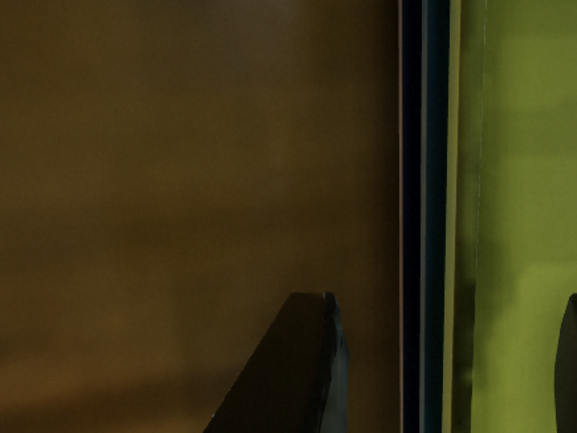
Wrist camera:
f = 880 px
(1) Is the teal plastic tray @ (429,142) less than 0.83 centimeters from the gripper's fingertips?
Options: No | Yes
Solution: No
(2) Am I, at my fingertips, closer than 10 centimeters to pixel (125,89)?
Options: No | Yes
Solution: Yes
